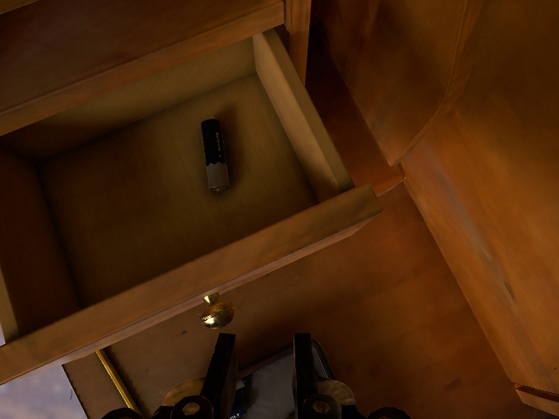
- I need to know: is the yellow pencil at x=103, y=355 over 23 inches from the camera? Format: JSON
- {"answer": false}
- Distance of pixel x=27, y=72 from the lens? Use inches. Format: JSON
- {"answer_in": 7.6}
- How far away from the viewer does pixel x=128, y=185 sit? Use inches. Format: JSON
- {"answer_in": 10.5}
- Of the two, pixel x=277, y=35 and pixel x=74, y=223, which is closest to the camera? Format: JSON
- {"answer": "pixel x=277, y=35"}
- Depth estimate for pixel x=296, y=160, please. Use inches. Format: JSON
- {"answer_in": 10.4}
